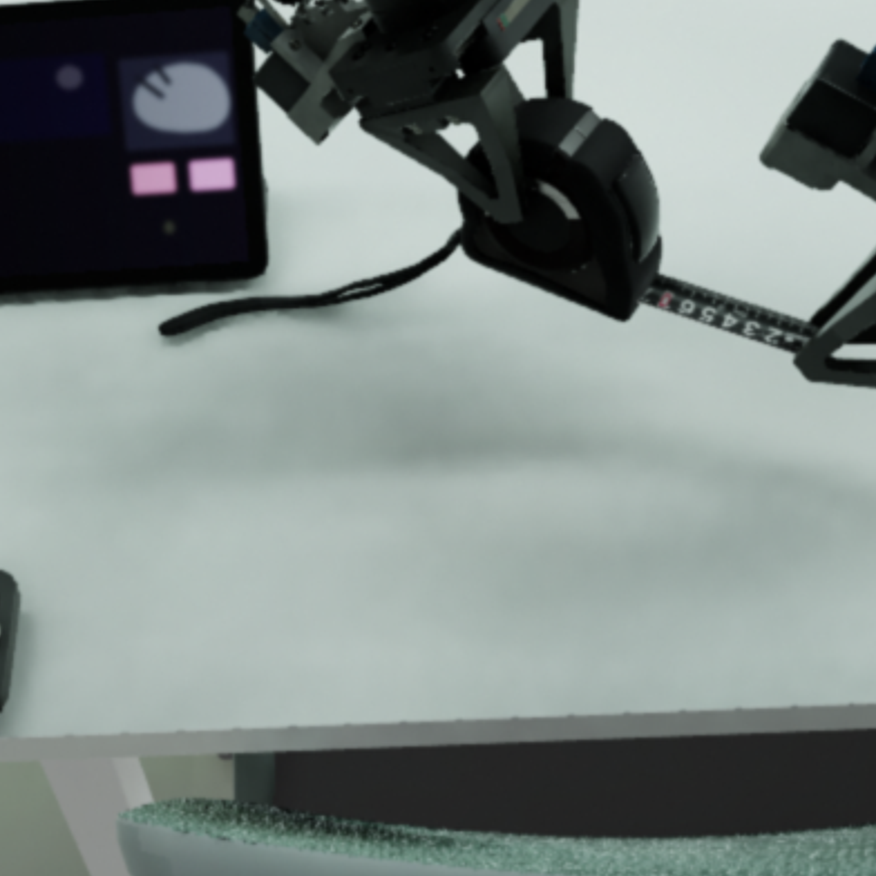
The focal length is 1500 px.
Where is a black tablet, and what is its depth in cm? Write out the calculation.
Position in the image: (110, 184)
Edges: (35, 2), (58, 290)
Size in pixels = √((58 − 35)² + (290 − 2)²) = 289 px
Real size ≈ 14.9 cm
Depth = focal length × real size / size in pixels = 1500 × 14.9 / 289 = 77.3 cm
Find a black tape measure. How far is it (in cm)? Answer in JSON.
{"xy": [570, 195], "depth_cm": 64.6}
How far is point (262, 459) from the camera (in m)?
0.741
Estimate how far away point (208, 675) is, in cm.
67.5
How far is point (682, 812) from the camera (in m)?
0.874
